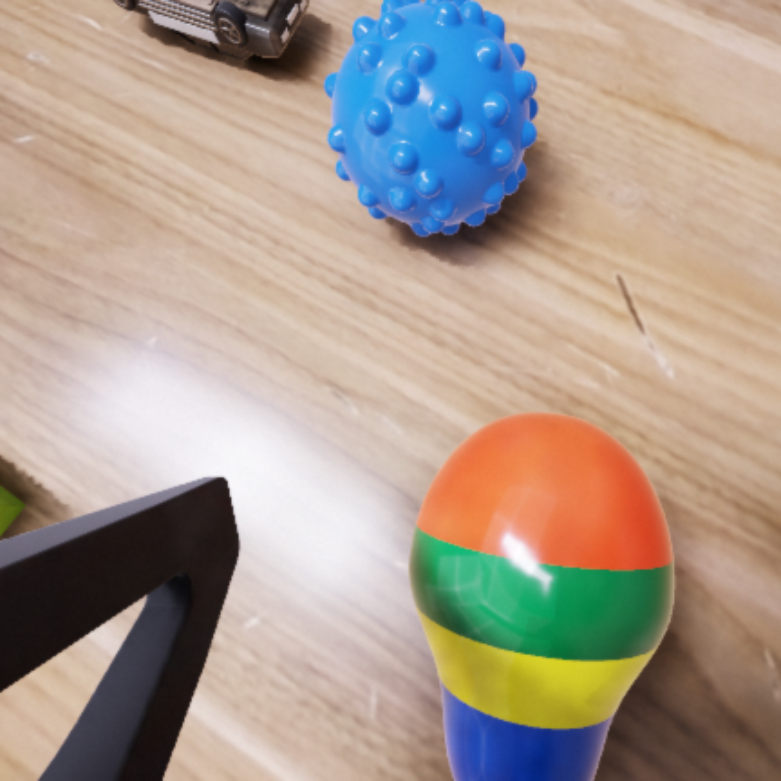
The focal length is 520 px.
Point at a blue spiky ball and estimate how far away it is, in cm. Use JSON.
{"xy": [432, 102], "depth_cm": 12.6}
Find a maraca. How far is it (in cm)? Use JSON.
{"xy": [559, 572], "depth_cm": 9.4}
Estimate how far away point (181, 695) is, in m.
0.065
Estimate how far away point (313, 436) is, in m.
0.160
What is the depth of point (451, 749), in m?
0.112
